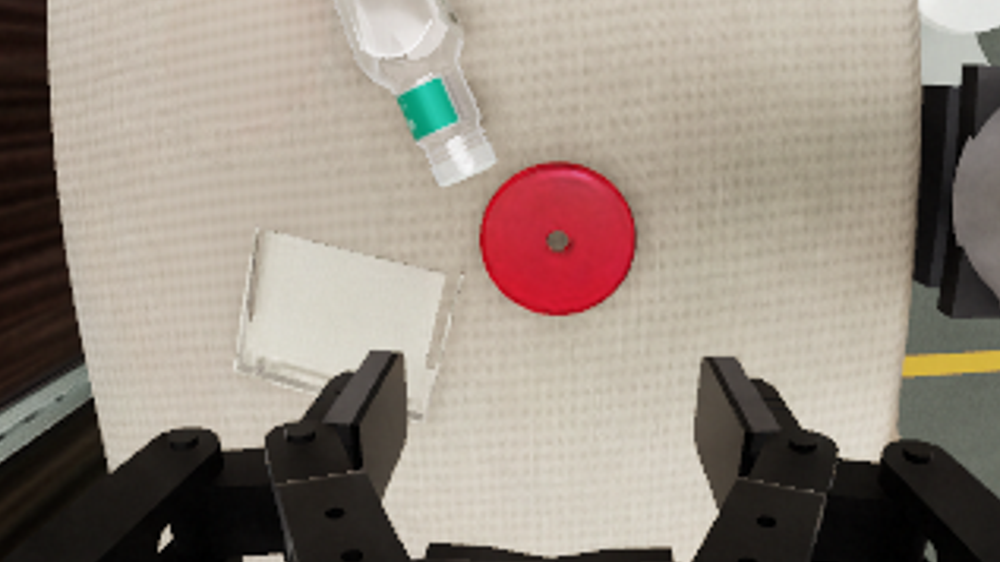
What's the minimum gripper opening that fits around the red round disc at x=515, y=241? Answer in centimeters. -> 9.6 centimeters, roughly.
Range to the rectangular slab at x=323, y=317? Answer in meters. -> The rectangular slab at x=323, y=317 sits about 0.466 meters away.
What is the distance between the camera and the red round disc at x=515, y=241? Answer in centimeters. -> The camera is 44.1 centimeters from the red round disc at x=515, y=241.
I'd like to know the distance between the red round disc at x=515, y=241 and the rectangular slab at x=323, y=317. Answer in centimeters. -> roughly 14.1 centimeters
